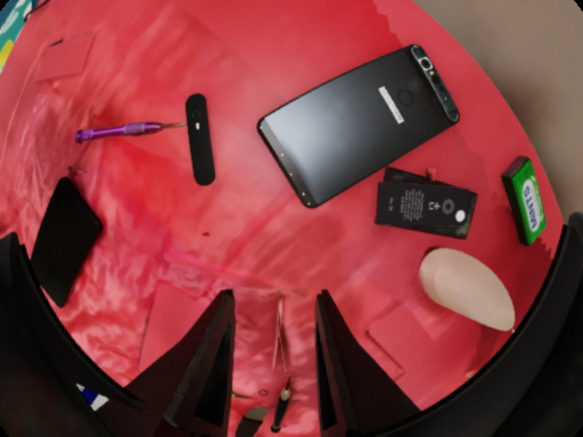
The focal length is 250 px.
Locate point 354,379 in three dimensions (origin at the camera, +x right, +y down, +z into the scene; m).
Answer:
(0.017, 0.043, 0.054)

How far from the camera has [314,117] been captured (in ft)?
0.53

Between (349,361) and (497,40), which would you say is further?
(497,40)

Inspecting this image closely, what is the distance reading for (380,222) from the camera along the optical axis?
0.586 ft

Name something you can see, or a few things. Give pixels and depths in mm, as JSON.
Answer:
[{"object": "black phone battery", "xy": [397, 207], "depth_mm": 176}, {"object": "green mint pack", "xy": [522, 191], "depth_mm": 163}, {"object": "purple screwdriver", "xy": [88, 137], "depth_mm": 162}, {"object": "dark grey phone", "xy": [369, 129], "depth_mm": 163}, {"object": "tweezers", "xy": [276, 338], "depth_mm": 202}]

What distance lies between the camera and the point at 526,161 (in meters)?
0.16

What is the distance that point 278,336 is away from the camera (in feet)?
0.65

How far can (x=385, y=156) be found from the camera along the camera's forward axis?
0.550 feet

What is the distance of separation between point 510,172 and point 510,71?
102 millimetres

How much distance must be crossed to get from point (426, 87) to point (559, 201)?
0.917 ft

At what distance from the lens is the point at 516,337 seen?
0.01 m

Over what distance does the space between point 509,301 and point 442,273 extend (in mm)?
64

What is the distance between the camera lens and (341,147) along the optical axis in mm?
166

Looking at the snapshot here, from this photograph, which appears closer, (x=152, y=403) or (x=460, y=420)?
(x=460, y=420)

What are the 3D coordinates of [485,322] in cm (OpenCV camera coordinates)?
(16.7, 9.0, 15.2)

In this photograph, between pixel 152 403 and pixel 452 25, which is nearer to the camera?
pixel 152 403

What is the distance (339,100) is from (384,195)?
0.08m

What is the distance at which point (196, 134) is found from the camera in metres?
0.17
